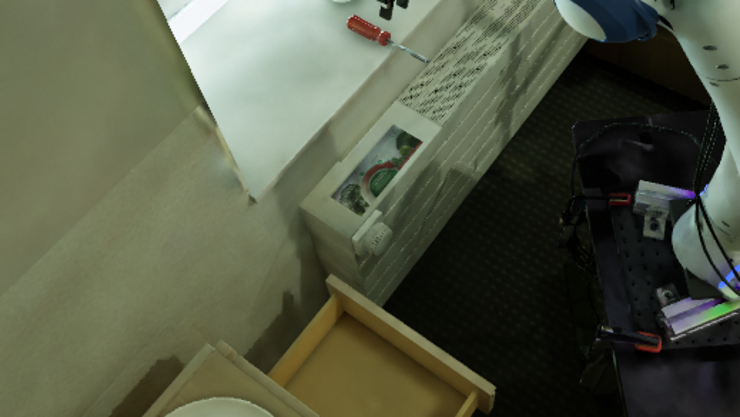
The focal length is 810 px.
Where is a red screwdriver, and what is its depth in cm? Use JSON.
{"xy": [361, 27], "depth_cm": 153.1}
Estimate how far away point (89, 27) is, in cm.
88.9
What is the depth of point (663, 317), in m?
1.254
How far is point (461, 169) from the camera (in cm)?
190.4
